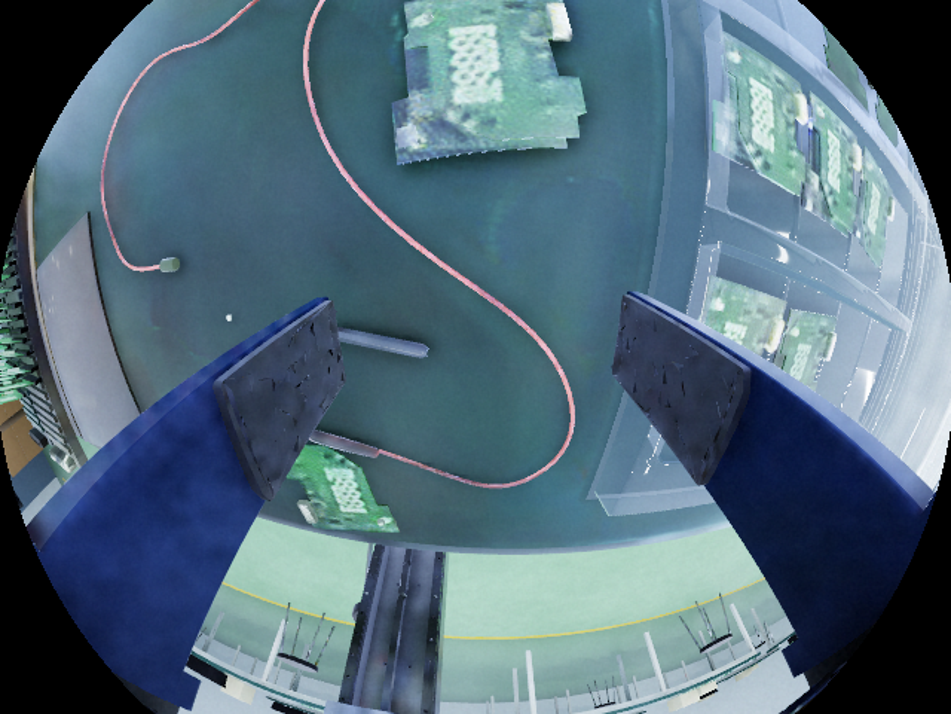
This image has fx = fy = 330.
The green circuit board seen at (346, 499) lies roughly 166 mm from the fingertips.
Pointing the fingers straight at the grey flat board seen at (110, 387) calls for a shift of 324 mm to the left and 59 mm down.
The axial distance from the jaws to the grey flat board seen at (110, 387) is 61 mm.
Measured left/right from the fingertips, the test probe seen at (366, 449) sits 60 mm to the left.
The off-center distance of the point at (367, 512) from the gripper centerline is 72 mm to the left.
From the current fingertip position, the point at (534, 91) is reached by moving 24 mm to the right, 89 mm up and 51 mm forward.
The along-axis distance from the fingertips to the test probe seen at (366, 449) works out to 52 mm.
